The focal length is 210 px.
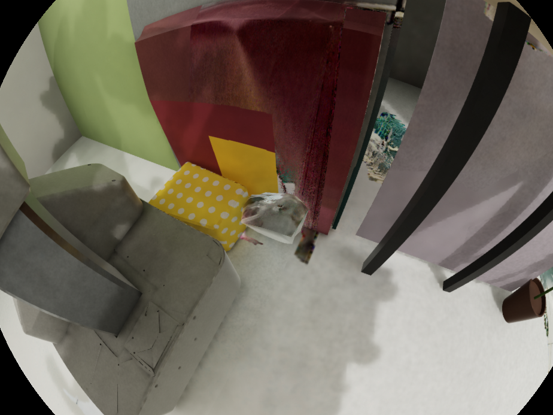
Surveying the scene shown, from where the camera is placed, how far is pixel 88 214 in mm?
334

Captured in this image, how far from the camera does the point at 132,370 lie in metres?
0.259

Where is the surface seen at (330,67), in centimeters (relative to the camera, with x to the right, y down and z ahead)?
(8.4, -22.4, 28.3)

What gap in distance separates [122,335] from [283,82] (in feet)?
1.922

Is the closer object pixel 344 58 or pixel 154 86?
pixel 344 58

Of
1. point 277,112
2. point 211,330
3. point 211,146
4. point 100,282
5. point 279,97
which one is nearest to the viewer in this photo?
point 100,282

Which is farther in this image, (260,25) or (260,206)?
(260,206)

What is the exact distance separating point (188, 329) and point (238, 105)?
0.471 meters

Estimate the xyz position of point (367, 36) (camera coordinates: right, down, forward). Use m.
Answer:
(0.128, -0.248, 0.218)

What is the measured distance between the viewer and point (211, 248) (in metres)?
0.426

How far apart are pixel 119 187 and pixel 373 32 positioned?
1.859 ft

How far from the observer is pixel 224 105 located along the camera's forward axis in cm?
44.8

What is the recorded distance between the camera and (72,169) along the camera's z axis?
0.384 metres

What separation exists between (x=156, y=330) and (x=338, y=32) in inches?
23.37

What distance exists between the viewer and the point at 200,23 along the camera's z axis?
293mm

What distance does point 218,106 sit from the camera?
456mm

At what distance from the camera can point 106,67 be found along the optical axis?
559 mm

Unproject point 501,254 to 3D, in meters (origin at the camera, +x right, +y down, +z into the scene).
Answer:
(0.579, 0.123, 0.319)

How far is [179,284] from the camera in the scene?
37.6 cm

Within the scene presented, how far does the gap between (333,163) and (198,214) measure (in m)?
0.387

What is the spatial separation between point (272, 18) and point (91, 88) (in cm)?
113.1

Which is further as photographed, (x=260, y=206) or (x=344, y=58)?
(x=260, y=206)

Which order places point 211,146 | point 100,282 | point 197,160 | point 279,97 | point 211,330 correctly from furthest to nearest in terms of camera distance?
1. point 197,160
2. point 211,146
3. point 211,330
4. point 279,97
5. point 100,282
